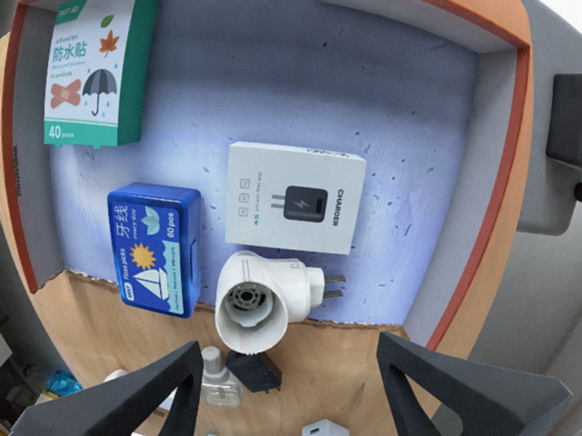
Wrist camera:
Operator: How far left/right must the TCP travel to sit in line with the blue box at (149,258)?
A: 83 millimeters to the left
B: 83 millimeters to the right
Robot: A
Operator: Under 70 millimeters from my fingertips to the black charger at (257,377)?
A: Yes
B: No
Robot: B
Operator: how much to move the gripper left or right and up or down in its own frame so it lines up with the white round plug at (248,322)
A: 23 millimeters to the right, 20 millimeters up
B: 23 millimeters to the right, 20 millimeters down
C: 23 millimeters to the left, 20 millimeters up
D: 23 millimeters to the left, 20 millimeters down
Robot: D
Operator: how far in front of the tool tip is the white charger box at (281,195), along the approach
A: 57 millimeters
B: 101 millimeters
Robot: A
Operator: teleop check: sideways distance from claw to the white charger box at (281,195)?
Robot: 2 millimeters to the left
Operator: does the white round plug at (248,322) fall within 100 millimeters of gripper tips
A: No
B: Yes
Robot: B
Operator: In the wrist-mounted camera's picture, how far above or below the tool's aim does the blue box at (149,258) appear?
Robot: 17 millimeters up
